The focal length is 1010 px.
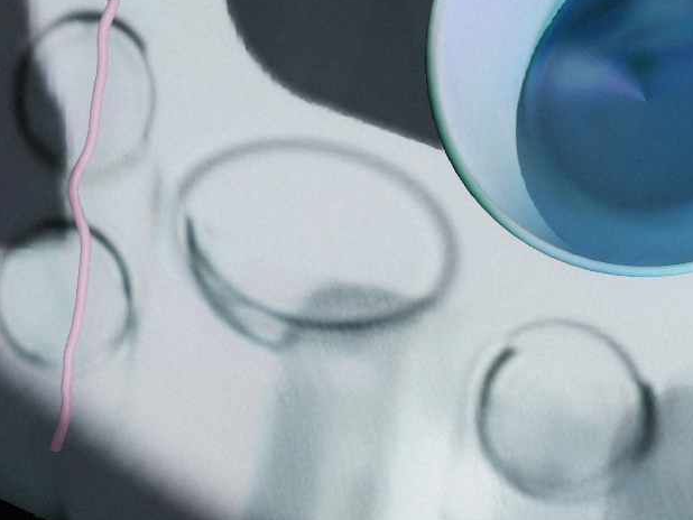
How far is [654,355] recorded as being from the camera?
0.25m

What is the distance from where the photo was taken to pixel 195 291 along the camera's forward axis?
0.933ft

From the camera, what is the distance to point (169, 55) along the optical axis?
28.2cm

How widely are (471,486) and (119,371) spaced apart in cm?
10.6

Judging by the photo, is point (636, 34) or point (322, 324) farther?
point (322, 324)

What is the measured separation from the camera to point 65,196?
0.29 metres

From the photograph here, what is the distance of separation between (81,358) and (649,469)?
0.537 ft

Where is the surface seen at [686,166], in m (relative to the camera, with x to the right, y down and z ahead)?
(0.082, -0.023, 0.241)

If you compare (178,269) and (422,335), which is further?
(178,269)

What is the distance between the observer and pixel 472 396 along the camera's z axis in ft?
0.86

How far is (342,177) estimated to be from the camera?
10.61 inches

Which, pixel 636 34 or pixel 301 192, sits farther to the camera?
pixel 301 192

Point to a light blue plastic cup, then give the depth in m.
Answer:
(611, 110), 0.246 m

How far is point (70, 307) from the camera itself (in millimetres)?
297

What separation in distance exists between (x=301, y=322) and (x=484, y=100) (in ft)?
0.32

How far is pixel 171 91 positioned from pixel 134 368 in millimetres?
79

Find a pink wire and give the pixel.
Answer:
(96, 87)

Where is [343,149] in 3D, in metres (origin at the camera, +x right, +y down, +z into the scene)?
(-0.001, -0.029, 0.270)

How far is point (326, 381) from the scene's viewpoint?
10.79 inches
